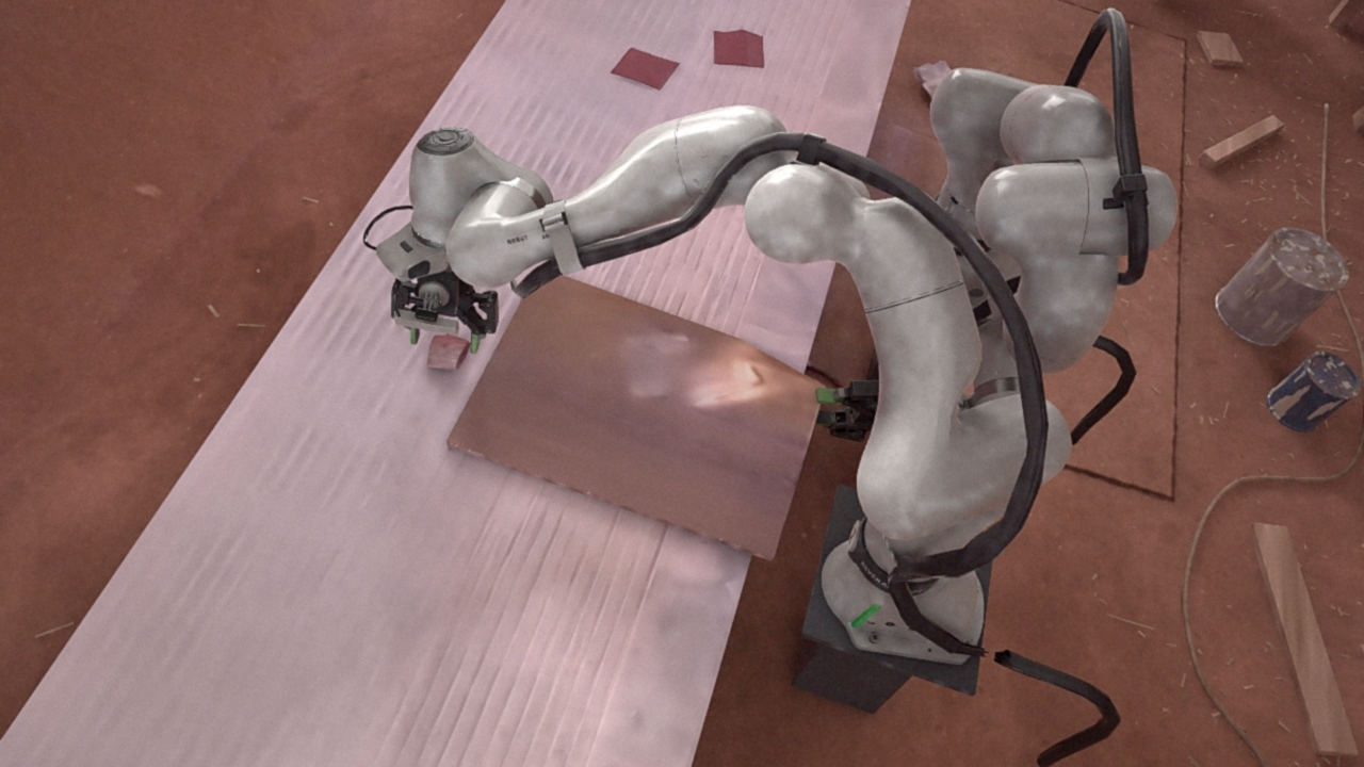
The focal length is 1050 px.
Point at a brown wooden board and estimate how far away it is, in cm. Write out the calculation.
Location: (584, 423)
Endpoints: (491, 355), (802, 466)
Apparent span = sqrt((802 - 491)^2 + (466 - 355)^2) = 330 px
True span ≈ 48.4 cm
Depth = focal length * true span / apparent span = 1050 * 48.4 / 330 = 154.0 cm
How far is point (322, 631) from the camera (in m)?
1.290
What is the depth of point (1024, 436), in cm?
112.0
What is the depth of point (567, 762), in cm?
124.9
